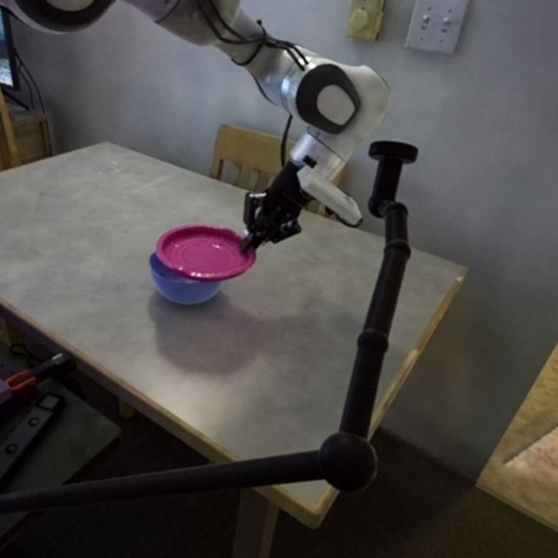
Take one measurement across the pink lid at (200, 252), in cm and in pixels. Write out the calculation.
Physical size: about 17.5 cm
Edge pixels: (156, 252), (256, 252)
Apparent size = 256 - 156 = 100 px
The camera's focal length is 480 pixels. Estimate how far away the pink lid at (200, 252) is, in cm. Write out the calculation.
Distance from the camera = focal length * physical size / apparent size = 480 * 17.5 / 100 = 84.0 cm
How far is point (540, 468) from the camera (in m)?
1.552
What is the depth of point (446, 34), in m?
1.040
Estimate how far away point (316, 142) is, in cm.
77.2
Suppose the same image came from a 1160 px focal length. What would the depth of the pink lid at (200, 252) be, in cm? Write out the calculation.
Distance from the camera = focal length * physical size / apparent size = 1160 * 17.5 / 100 = 203.0 cm
